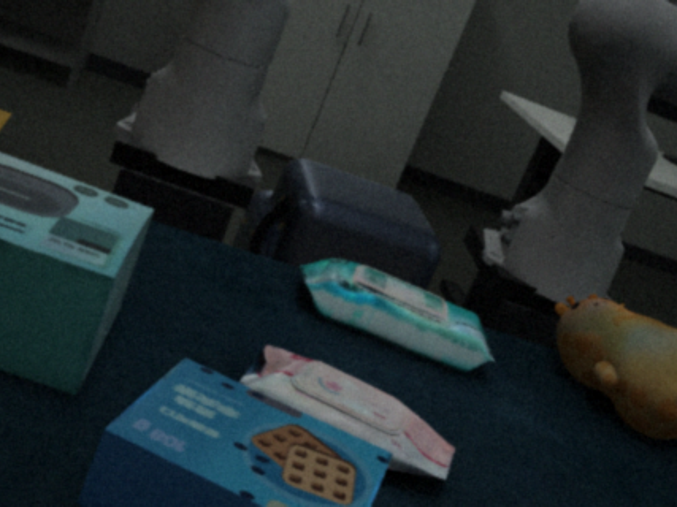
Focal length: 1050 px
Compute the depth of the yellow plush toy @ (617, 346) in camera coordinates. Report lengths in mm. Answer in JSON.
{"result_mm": 1088}
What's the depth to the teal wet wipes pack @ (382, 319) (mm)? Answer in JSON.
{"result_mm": 1029}
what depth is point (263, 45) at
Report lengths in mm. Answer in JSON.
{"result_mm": 1221}
